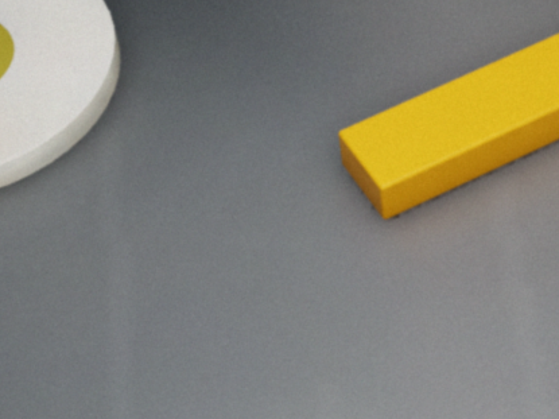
far object the point at (x=257, y=62) vs the point at (x=461, y=404): the point at (x=257, y=62)
the yellow rectangular block seen at (x=389, y=159) distance from viewpoint: 0.464 metres
camera-to-point at (x=297, y=186) distance: 0.482 metres
measured depth of the point at (x=11, y=384): 0.446 metres
Distance (the yellow rectangular block seen at (x=389, y=159), the point at (x=185, y=266)): 0.066 metres
